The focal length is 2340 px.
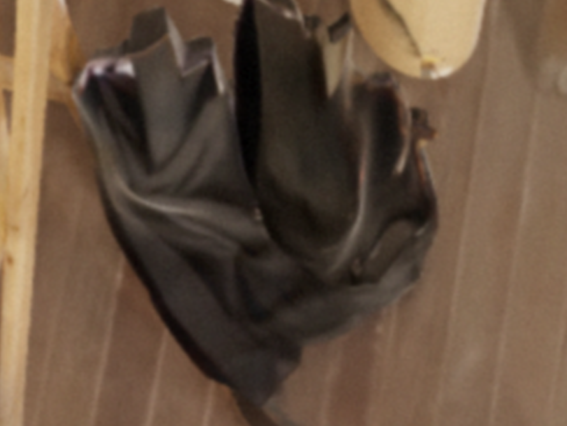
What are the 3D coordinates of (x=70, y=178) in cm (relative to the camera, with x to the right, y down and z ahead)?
(-24.7, -4.1, 272.1)

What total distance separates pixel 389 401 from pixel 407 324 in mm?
91

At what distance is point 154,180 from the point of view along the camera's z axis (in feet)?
7.528

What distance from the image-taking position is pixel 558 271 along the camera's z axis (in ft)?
8.879

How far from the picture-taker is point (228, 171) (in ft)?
7.800

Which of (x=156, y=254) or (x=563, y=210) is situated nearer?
(x=156, y=254)

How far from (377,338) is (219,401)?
0.638ft

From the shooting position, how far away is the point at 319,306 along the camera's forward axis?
100.90 inches

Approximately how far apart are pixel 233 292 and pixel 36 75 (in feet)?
1.604

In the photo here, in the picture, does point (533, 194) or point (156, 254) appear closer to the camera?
point (156, 254)

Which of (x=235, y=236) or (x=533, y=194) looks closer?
(x=235, y=236)

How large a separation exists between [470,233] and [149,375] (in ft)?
1.328

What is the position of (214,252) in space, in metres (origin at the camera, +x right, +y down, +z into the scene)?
(-0.073, 0.042, 2.502)

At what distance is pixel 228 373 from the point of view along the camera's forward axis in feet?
8.452

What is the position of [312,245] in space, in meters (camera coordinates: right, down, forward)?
(0.030, 0.034, 2.422)

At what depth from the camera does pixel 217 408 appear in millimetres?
2660

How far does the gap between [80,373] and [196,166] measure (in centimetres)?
42.9

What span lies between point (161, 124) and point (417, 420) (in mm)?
565

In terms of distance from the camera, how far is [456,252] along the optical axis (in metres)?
2.709

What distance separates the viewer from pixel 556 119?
2.749 meters

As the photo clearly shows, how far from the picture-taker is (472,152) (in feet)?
8.981
